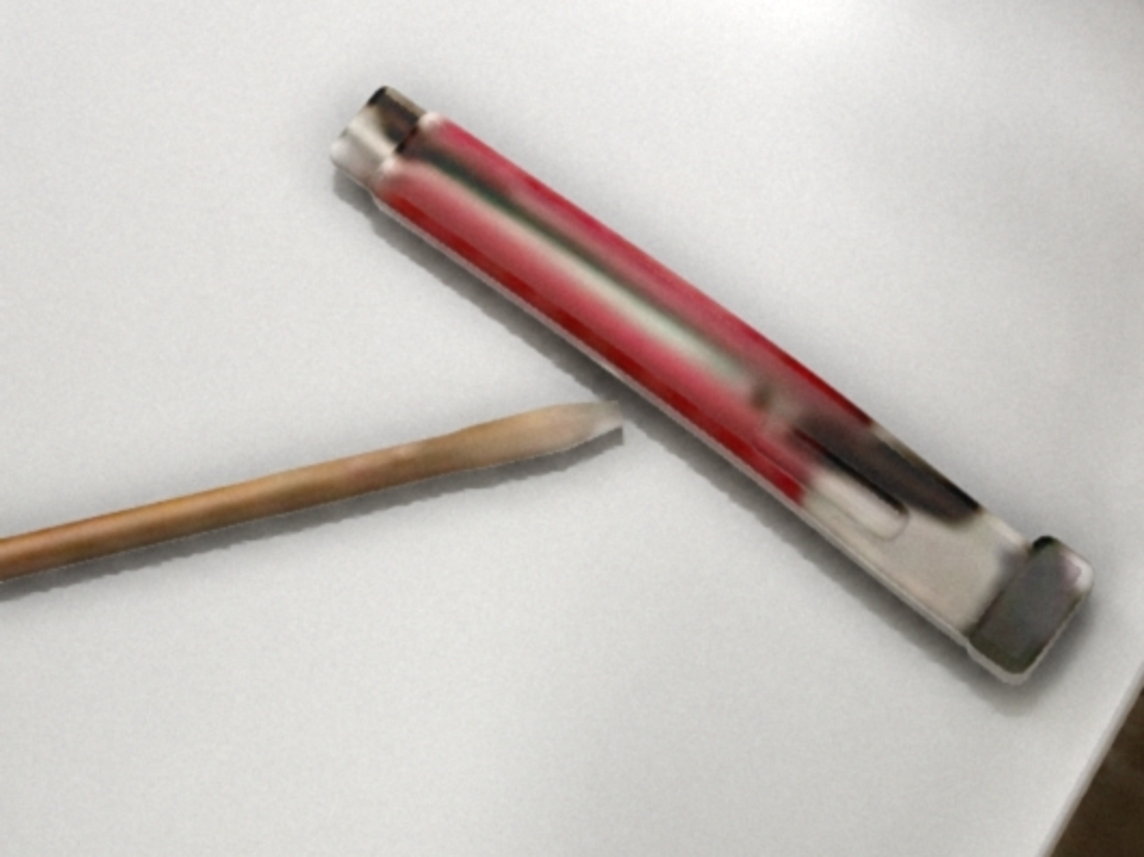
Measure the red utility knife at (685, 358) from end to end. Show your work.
Real size: about 14.3 cm
Edge pixels: (353, 117), (1061, 632)
Size in the image = sqrt((1061 - 353)^2 + (632 - 117)^2) = 875 px
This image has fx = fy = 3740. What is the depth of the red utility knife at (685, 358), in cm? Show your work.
Distance = focal length * real size / size in the image = 3740 * 14.3 / 875 = 61.1 cm
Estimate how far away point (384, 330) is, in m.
0.609
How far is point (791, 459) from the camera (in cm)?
58.7
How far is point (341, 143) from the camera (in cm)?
60.8
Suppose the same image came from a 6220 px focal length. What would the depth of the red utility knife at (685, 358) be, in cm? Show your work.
Distance = focal length * real size / size in the image = 6220 * 14.3 / 875 = 101.7 cm
